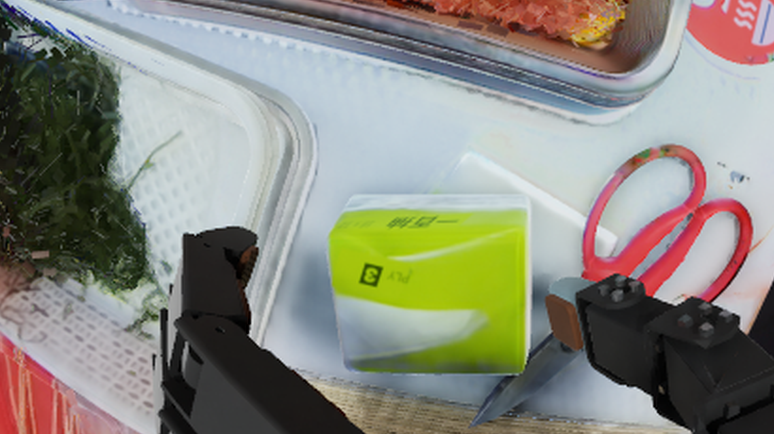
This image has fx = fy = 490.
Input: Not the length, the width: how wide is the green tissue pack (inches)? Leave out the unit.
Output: 3.8
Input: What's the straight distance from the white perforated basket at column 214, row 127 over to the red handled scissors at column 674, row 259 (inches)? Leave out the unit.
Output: 11.0
